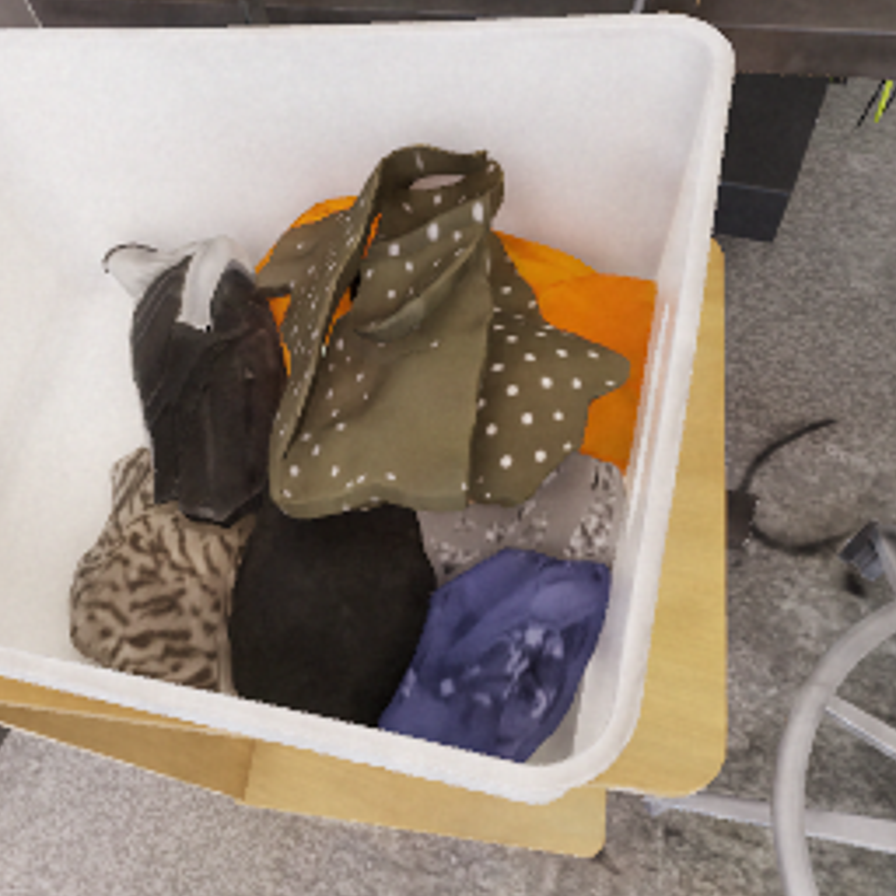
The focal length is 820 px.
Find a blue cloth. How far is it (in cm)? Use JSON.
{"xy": [519, 603], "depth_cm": 32.5}
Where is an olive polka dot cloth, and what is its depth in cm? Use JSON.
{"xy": [414, 348], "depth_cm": 32.4}
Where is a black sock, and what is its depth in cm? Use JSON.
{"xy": [194, 306], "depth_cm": 43.4}
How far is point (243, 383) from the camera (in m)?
0.41
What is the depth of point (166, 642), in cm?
39.3
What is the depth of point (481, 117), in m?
0.36
